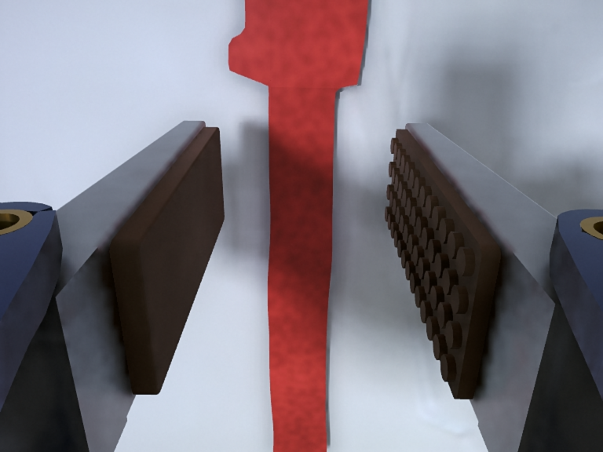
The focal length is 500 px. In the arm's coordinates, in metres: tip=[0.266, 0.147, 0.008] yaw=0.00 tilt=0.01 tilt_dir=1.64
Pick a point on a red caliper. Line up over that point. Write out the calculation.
Red caliper: pixel (301, 33)
Where the gripper would land: (304, 145)
Gap right in the image ≈ -0.001 m
Gap up in the image ≈ 0.026 m
Image right, in the arm's axes = (cos(yaw), sin(yaw)) = (cos(0.00), sin(0.00)) = (1.000, 0.000)
Image up, in the arm's axes = (-sin(yaw), cos(yaw)) = (0.000, 1.000)
Move = gap right × image right + gap up × image up = -0.001 × (1.000, 0.000) + 0.026 × (0.000, 1.000) = (-0.001, 0.026) m
New position = tip + move = (0.266, 0.147) + (-0.001, 0.026) = (0.265, 0.173) m
Distance to move = √((-0.001)² + 0.026²) = 0.026 m
Lined up before the move (within 0.02 m)? 0.026 ≥ 0.02, so no
